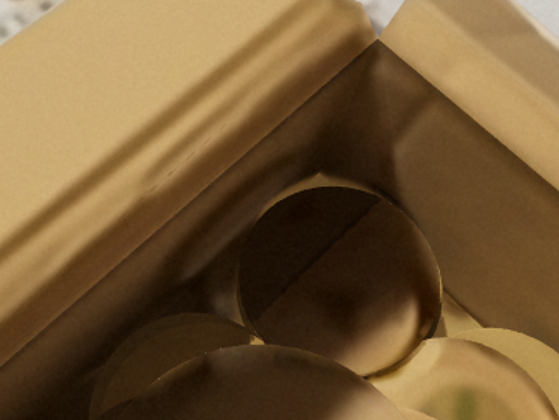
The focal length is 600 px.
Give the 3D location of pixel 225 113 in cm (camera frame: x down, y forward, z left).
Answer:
(-2.2, 13.2, 1.2)

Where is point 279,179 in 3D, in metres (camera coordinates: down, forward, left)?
(-0.009, 0.176, 0.001)

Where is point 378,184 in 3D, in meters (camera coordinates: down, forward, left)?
(-0.008, 0.189, -0.030)

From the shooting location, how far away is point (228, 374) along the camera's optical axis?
9.7 cm

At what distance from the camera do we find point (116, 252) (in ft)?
0.393

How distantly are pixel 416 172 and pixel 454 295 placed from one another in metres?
0.053

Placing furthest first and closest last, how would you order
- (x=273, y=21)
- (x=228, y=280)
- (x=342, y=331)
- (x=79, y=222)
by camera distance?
(x=228, y=280) → (x=342, y=331) → (x=273, y=21) → (x=79, y=222)

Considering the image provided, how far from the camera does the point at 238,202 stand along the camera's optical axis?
0.524 feet

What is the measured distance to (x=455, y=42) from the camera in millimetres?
144

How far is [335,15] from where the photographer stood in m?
0.144

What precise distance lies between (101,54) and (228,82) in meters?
0.041

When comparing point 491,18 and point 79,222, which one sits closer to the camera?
point 79,222

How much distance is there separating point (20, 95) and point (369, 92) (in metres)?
0.092

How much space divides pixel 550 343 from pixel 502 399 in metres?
0.028

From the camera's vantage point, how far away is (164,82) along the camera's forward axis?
137mm

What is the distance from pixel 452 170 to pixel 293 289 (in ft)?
0.171

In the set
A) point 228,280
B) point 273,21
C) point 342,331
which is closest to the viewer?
point 273,21

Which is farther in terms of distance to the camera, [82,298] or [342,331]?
[342,331]

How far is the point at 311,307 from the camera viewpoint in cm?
16.4

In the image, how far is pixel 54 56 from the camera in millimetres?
160

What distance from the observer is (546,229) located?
148 mm

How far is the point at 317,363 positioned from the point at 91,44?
108 mm
